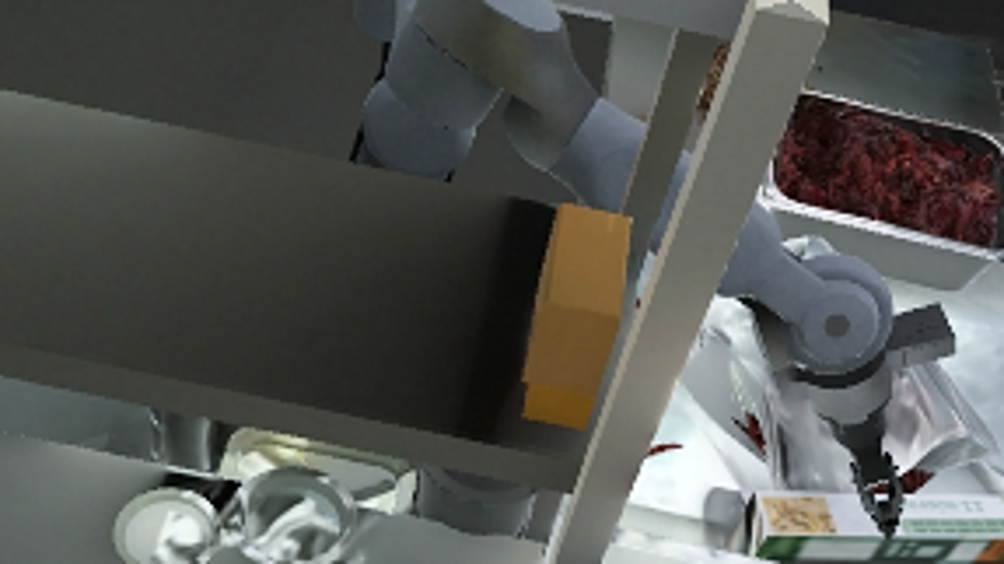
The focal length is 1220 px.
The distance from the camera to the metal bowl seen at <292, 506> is 104.0 centimeters.
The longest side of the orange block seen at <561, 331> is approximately 10.6 centimeters.
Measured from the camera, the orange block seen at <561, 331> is 67.7 centimeters away.
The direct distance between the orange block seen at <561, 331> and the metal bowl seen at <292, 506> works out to 42.8 centimeters.
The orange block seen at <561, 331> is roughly 4.6 centimeters across.
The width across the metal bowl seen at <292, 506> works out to 10.7 centimeters.
